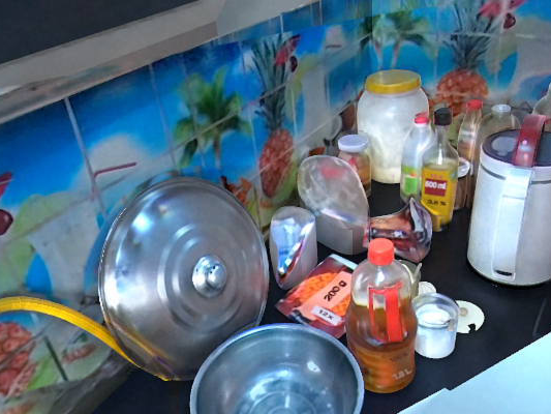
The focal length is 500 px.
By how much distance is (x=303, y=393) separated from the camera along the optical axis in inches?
30.91

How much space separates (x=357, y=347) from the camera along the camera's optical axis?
2.437ft

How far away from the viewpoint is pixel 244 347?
797mm

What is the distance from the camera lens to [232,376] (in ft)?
2.58

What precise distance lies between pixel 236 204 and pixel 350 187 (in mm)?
249

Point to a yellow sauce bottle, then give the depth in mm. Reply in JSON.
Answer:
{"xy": [446, 156], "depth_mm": 1016}

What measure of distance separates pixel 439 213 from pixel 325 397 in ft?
1.66

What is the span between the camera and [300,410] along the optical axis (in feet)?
2.50

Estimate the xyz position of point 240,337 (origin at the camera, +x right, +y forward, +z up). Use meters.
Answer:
(-0.056, 0.795, -0.210)

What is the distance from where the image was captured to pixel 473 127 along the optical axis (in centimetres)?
113.7

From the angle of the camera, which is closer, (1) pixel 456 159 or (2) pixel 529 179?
(2) pixel 529 179

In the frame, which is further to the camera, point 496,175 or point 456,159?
point 456,159

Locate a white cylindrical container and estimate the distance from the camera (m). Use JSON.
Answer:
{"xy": [517, 216], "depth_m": 0.774}

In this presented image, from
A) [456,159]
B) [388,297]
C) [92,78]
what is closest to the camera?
[92,78]

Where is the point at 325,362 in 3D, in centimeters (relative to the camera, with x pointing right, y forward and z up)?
(7.8, 77.6, -24.4)

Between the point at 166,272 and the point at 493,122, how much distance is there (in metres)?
0.73

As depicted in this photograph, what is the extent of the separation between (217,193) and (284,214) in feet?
0.66

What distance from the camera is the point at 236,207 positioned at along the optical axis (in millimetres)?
893

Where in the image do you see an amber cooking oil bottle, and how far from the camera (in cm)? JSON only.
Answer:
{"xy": [393, 342], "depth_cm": 71.2}

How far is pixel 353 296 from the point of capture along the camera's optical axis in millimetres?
721

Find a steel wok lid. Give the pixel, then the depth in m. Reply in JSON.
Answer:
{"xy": [170, 258], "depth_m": 0.763}
